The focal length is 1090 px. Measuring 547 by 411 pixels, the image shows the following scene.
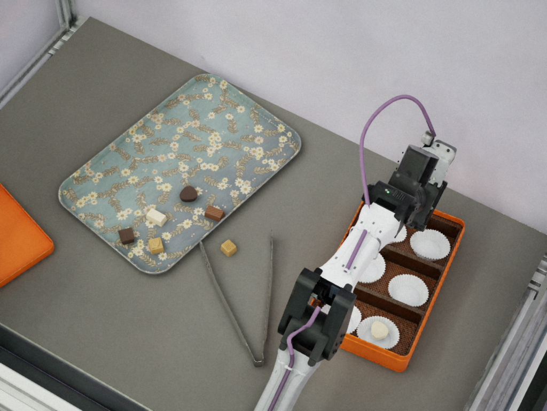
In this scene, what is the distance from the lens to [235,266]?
207.4 cm

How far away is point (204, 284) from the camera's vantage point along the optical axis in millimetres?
2051

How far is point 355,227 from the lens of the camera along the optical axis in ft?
5.621

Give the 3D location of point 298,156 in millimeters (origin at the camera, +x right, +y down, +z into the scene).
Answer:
(51, -99, 2222)

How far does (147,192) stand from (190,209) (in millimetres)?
95

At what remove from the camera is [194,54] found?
2.319 meters

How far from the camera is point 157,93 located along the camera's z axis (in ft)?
7.555

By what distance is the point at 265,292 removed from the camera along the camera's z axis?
6.707 feet

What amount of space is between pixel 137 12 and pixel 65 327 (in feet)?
2.346

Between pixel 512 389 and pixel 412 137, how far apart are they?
0.518 m

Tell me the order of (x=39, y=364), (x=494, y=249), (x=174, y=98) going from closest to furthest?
(x=39, y=364) → (x=494, y=249) → (x=174, y=98)

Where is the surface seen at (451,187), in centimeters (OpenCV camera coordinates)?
(35.8, -3.6, 219.6)

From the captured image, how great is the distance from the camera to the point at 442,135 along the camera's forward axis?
2.090 metres

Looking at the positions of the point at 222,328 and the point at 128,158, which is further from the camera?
the point at 128,158

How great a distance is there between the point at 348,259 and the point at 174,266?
1.649ft

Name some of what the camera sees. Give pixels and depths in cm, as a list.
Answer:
- white rectangular chocolate [156, 218]: 210.4 cm
- blue floral tray [214, 130]: 224.3 cm
- brown rectangular chocolate [212, 213]: 211.2 cm
- white paper cup [439, 248]: 209.4 cm
- orange box [360, 345]: 194.5 cm

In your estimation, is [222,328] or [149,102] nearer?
[222,328]

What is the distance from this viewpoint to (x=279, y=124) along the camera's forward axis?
2.251m
